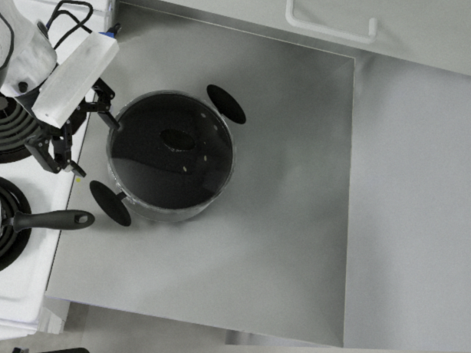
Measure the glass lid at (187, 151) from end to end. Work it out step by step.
Real span: about 23.1 cm
Edges: (106, 151), (236, 151)
Apparent span = 236 - 106 = 130 px
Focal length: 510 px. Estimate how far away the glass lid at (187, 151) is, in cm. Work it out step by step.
Distance from the camera = focal length * real span / apparent span = 510 * 23.1 / 130 = 90.6 cm
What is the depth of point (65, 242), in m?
0.924
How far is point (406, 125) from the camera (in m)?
0.892
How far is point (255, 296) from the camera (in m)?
0.953
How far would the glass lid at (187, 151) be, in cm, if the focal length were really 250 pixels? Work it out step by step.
Distance from the camera = focal length * real span / apparent span = 250 * 23.1 / 130 = 44.4 cm
